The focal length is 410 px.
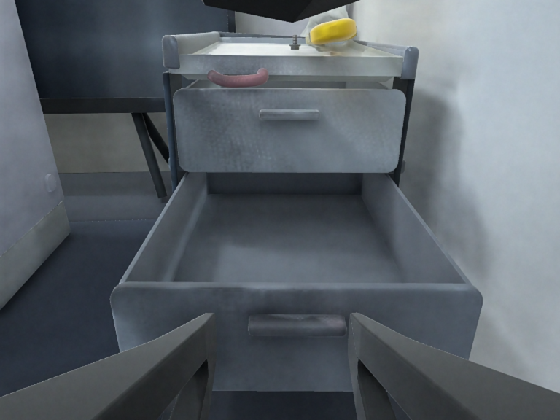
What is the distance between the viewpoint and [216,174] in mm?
293

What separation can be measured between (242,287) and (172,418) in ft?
0.133

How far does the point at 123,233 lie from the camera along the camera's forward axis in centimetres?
36.5

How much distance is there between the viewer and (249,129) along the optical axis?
21.2 centimetres

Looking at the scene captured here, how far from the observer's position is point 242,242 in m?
0.233

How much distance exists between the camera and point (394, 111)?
0.683ft

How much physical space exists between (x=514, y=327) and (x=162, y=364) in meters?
0.151

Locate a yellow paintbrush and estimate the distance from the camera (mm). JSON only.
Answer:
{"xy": [335, 33], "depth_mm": 164}

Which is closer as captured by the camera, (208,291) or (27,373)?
(208,291)

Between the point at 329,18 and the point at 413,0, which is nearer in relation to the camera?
the point at 413,0

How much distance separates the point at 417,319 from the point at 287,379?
0.049 m

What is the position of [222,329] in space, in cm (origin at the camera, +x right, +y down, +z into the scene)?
(-1.9, 3.9, 13.2)

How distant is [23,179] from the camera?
0.960ft

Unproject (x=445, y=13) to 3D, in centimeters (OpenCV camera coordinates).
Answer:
(8.9, -10.6, 22.1)

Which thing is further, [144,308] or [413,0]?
[413,0]

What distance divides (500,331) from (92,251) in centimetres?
29.6

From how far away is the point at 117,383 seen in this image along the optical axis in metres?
0.061

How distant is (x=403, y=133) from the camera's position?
218 mm
